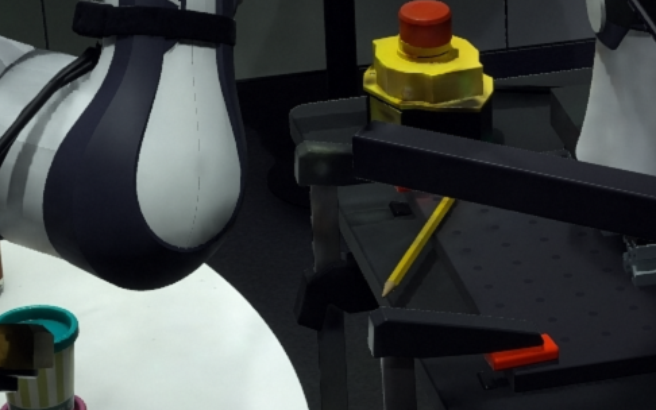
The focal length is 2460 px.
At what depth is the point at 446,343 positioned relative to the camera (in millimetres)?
1413

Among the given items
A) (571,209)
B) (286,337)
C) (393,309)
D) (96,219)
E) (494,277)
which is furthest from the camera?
(286,337)

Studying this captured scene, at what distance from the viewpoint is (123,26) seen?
3.607ft

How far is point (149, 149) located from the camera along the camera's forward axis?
109.7 cm

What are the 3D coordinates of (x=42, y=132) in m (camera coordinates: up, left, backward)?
(0.033, 0.130, -1.121)

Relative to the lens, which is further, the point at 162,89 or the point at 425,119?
the point at 425,119

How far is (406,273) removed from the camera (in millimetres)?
1563

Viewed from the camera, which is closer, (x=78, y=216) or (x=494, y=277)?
(x=78, y=216)

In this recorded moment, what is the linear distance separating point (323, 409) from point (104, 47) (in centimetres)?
63.1

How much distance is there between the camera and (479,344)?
4.651 feet

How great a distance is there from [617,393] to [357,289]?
0.281 metres

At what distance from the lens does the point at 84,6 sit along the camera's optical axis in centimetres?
111.4

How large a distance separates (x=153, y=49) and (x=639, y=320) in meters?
0.474

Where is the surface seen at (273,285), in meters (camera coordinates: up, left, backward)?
(-0.103, 0.070, -3.172)

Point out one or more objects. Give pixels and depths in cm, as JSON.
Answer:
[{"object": "pencil", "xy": [390, 287], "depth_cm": 150.8}]

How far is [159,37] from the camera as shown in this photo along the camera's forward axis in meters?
1.102

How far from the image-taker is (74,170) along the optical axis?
1096mm

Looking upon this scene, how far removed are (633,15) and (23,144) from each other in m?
0.482
